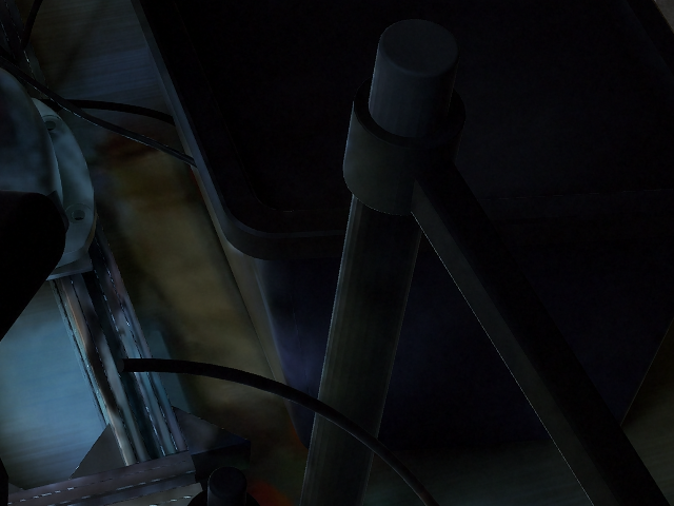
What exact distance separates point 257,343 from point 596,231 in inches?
10.98

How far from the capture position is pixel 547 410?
0.824 m

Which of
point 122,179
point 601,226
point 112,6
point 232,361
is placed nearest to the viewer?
point 601,226

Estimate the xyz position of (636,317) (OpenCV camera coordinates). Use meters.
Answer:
(0.174, 0.038, 1.122)

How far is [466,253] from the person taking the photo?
0.834 meters

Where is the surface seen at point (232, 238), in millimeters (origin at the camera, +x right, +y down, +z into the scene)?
(-56, -8, 1028)

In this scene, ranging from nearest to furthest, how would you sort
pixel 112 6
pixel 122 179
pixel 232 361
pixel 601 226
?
pixel 601 226 → pixel 232 361 → pixel 122 179 → pixel 112 6

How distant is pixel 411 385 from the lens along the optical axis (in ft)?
3.732

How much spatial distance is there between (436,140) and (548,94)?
0.291m

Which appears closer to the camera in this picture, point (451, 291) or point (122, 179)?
point (451, 291)

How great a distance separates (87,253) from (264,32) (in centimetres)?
19.5

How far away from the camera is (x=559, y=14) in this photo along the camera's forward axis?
45.55 inches

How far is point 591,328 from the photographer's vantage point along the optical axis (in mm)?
1123

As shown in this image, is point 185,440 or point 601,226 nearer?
point 601,226

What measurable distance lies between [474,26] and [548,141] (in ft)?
0.322

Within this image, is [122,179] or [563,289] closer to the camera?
[563,289]

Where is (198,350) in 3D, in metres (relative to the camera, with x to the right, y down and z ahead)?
(-0.088, 0.062, 1.229)

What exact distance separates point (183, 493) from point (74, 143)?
264 mm

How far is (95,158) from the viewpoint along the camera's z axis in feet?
4.356

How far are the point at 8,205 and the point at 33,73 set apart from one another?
68.6 cm

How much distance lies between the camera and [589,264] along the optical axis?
108.0cm

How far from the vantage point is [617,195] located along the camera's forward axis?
3.434ft

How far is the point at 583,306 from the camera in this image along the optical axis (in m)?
1.107
